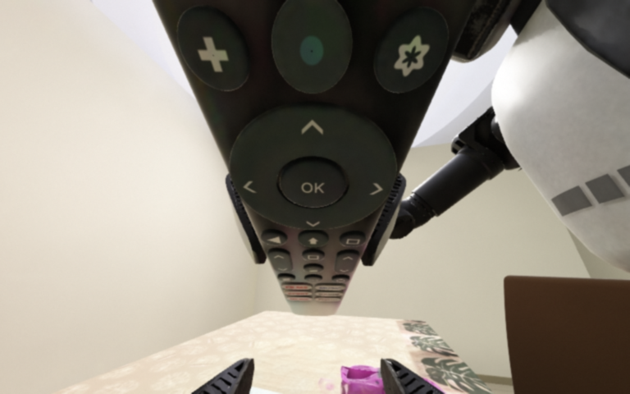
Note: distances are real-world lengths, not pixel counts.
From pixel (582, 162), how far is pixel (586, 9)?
0.15 meters
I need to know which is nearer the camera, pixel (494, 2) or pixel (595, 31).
pixel (595, 31)
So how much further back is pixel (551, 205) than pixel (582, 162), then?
0.06 meters
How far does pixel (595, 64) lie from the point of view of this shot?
0.18 meters
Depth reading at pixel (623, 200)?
0.18 meters
